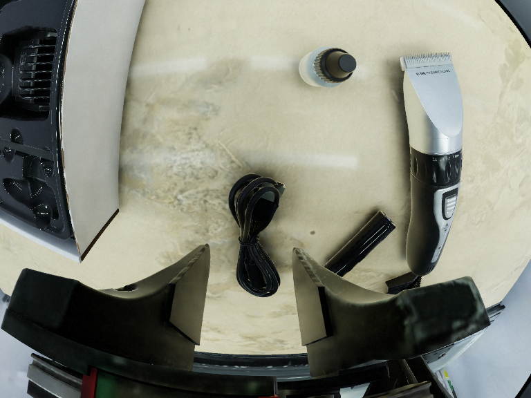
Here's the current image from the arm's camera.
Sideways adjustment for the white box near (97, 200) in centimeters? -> Left 9.7 cm.
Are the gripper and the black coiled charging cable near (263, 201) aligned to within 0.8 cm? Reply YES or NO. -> NO.
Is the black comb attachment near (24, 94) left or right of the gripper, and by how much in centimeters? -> Left 13.0 cm.
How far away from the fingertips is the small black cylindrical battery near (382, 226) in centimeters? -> 9.6 cm.
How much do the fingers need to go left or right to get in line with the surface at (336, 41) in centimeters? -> Right 5.3 cm.
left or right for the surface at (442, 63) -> Right.
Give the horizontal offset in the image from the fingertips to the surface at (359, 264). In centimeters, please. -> Right 9.6 cm.
